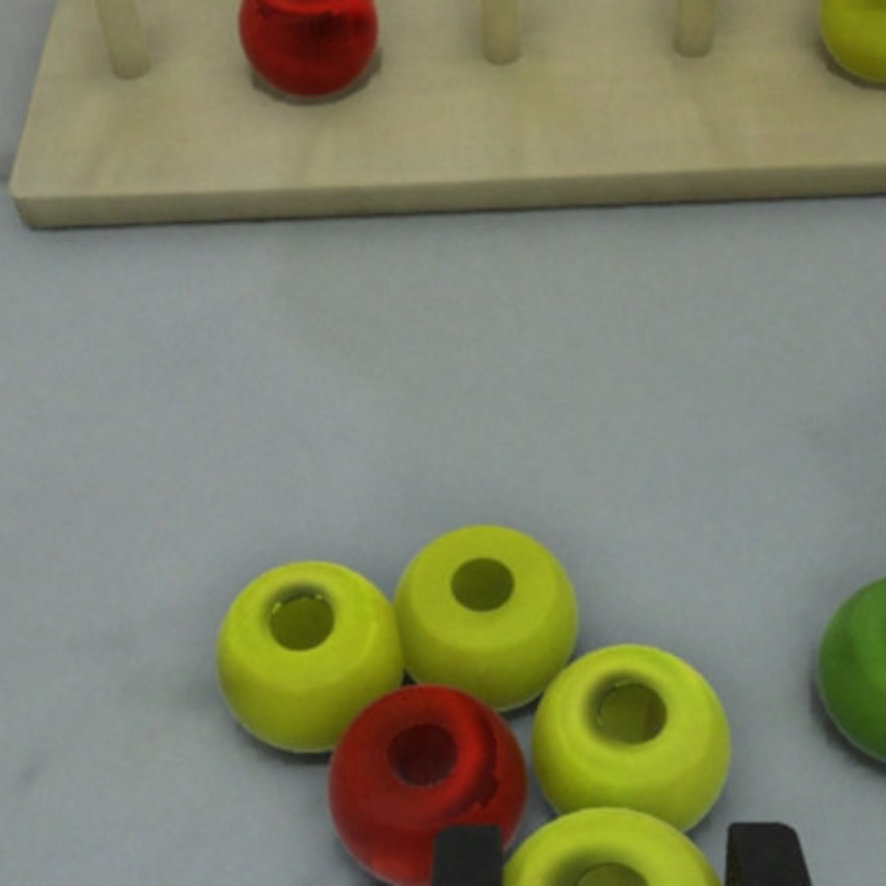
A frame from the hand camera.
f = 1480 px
The side-to-side move that centers the gripper on the yellow bead at (466, 589) is 0.019 m to the left.
The up/down move of the end effector in its own frame that lines it up with the yellow bead at (466, 589) is 0.007 m up.
